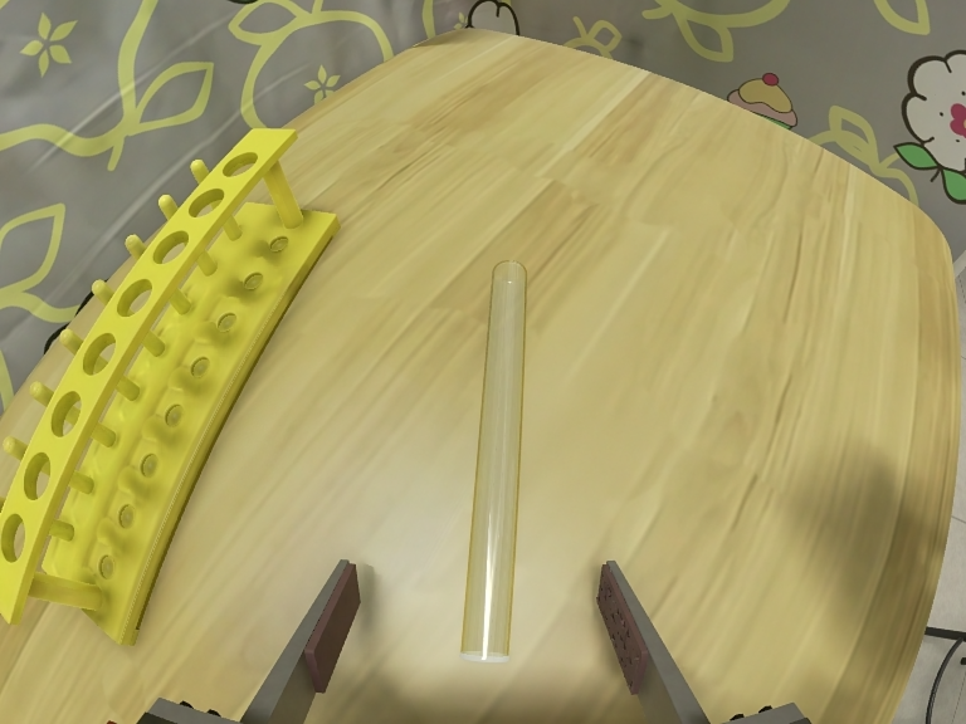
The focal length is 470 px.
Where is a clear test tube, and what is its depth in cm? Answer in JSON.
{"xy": [499, 482], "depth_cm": 19.1}
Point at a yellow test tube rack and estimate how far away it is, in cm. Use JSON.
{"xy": [144, 510], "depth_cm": 19.3}
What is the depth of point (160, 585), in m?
0.185
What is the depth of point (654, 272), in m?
0.267
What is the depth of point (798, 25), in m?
0.264
